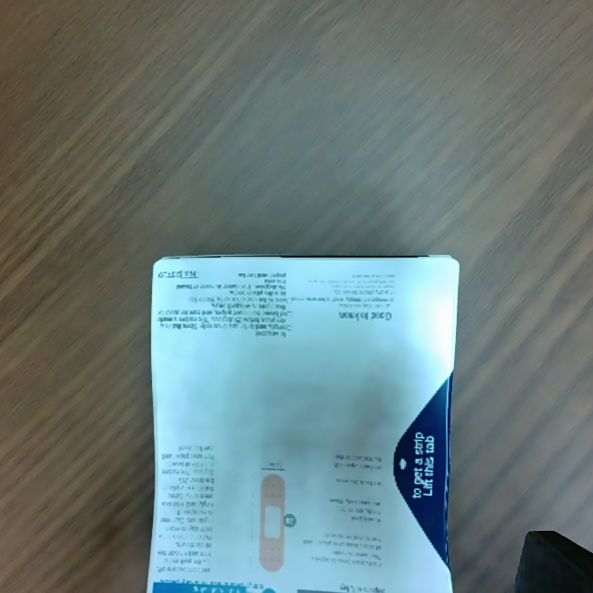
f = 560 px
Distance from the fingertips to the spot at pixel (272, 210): 12.0 cm.
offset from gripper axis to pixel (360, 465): 3.1 cm to the right / 1.4 cm down.
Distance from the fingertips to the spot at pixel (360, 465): 5.7 cm.
